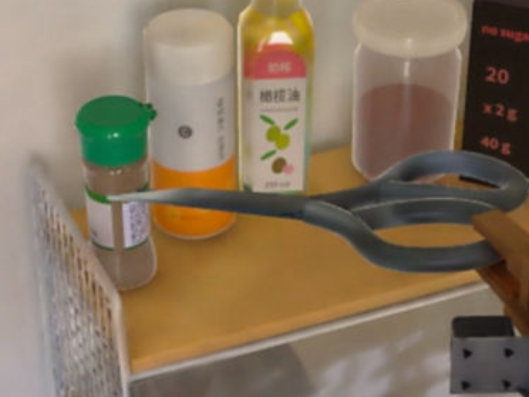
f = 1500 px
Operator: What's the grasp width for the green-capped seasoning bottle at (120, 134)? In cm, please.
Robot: 4
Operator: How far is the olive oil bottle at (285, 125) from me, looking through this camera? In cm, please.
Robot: 89
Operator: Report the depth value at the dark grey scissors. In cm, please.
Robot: 68
